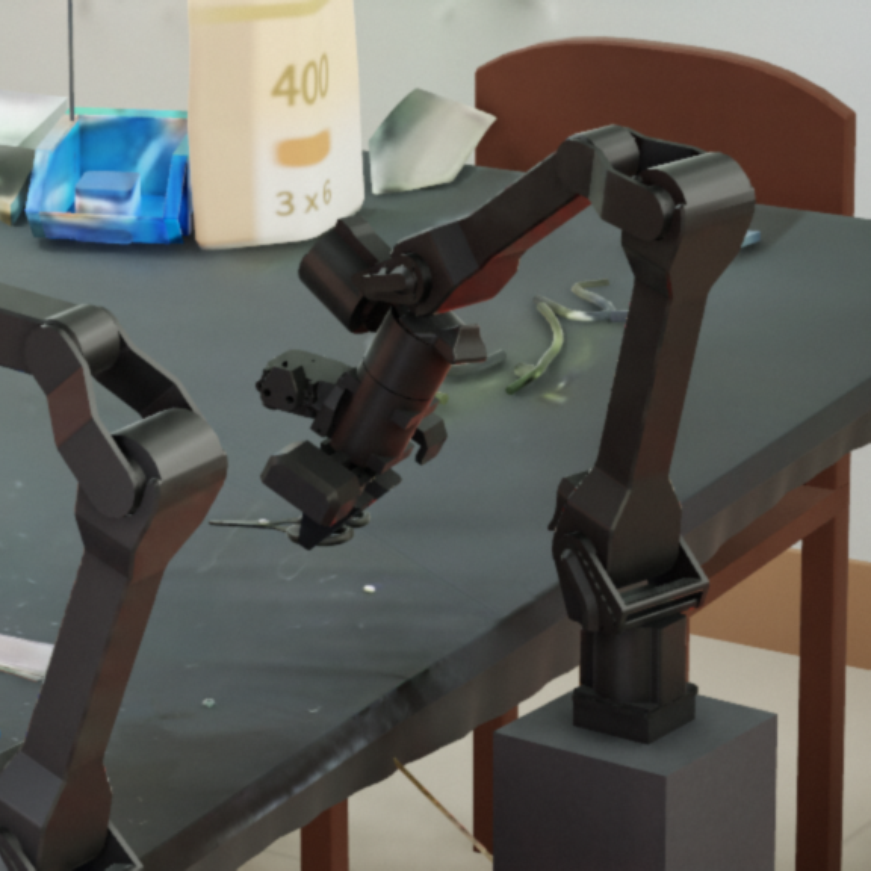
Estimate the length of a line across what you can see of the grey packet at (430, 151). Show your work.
Real size ≈ 8.7 cm
Opposite edges: (384, 120), (459, 171)
Size in the image = √((459 − 384)² + (171 − 120)²) = 91 px
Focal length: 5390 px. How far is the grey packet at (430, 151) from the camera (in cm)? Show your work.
Distance from the camera = focal length × real size / size in the image = 5390 × 8.7 / 91 = 515.3 cm
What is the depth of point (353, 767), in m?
3.73
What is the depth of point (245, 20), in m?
4.72
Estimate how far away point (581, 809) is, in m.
3.64
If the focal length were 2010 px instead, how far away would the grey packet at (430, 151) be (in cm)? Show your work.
Distance from the camera = focal length × real size / size in the image = 2010 × 8.7 / 91 = 192.2 cm
